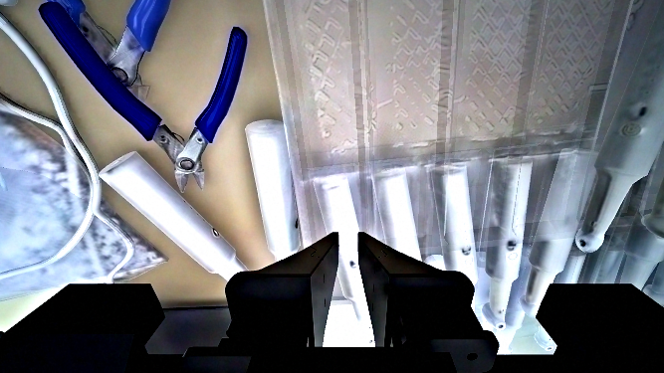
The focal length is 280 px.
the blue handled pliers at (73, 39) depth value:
16.7 centimeters
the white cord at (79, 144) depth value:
21.1 centimeters
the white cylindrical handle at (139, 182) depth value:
21.5 centimeters
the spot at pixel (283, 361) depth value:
6.4 centimeters
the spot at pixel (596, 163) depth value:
21.0 centimeters
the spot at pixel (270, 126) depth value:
20.7 centimeters
